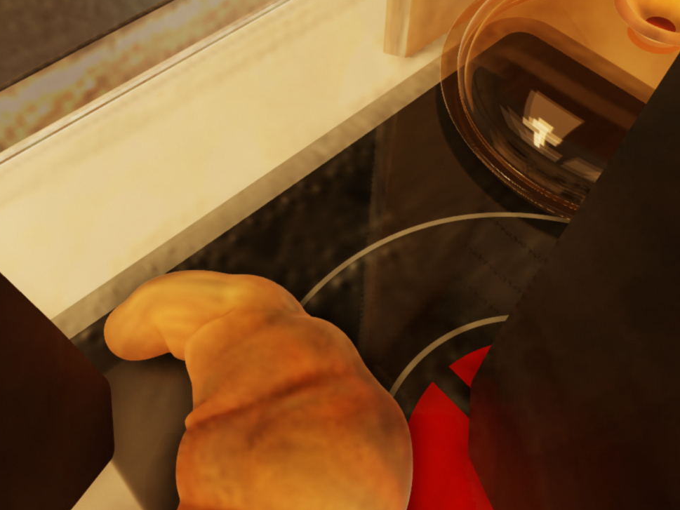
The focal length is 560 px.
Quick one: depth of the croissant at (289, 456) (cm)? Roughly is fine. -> approximately 7 centimetres
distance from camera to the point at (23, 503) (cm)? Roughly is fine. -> approximately 6 centimetres
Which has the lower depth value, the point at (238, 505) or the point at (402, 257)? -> the point at (238, 505)
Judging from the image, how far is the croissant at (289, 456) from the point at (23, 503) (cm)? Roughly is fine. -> approximately 3 centimetres
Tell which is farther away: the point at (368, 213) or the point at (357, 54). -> the point at (357, 54)
